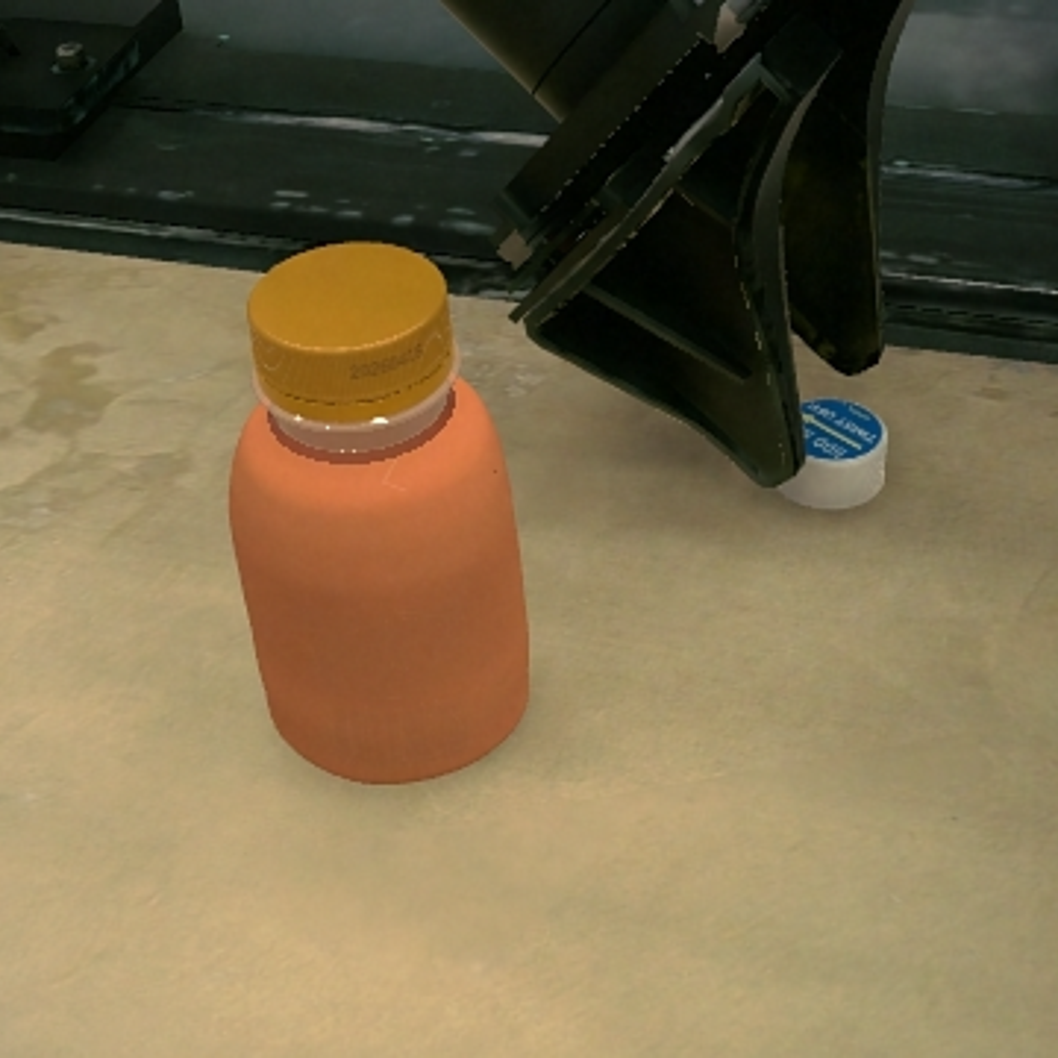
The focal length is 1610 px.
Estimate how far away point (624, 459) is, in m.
0.450
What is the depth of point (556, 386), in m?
0.478
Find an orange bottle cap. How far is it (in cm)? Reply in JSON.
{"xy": [298, 318], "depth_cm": 30.7}
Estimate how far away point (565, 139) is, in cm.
37.0
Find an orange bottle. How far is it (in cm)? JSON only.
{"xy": [386, 697], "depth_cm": 34.3}
